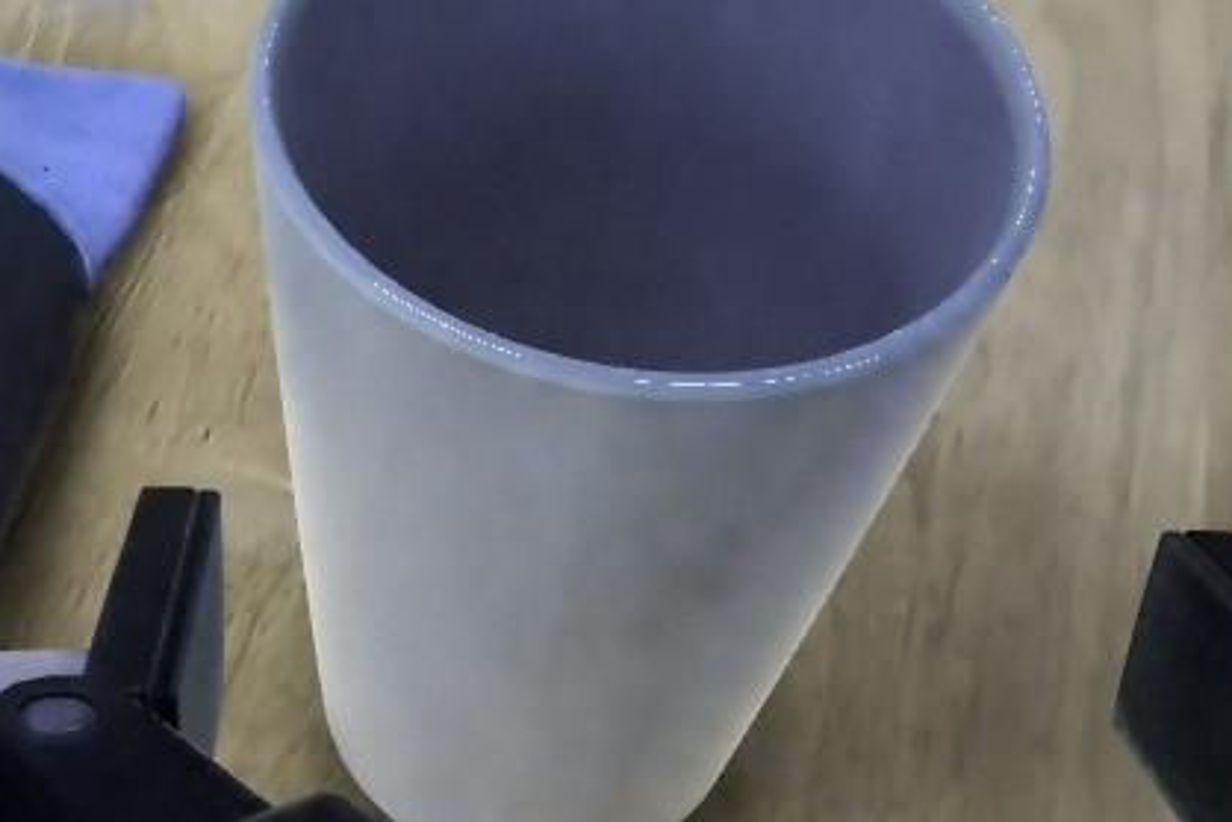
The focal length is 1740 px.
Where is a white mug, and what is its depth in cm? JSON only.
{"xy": [676, 131], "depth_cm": 23.4}
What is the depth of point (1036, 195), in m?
0.176
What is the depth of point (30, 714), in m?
0.115
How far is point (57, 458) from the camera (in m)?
0.311
